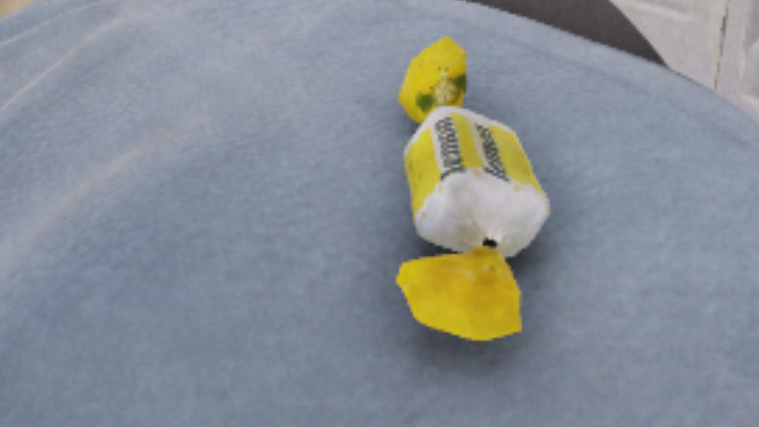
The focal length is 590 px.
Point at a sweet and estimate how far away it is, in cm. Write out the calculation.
Pixel: (503, 193)
Endpoints: (410, 187), (541, 189)
Apparent span = √((541 − 410)² + (189 − 187)²) = 131 px
Physical span ≈ 1.7 cm
Distance = focal length × physical span ÷ apparent span = 590 × 1.7 ÷ 131 = 7.7 cm
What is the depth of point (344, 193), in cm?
8.3
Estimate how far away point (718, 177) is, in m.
0.086
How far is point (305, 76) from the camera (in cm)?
11.4
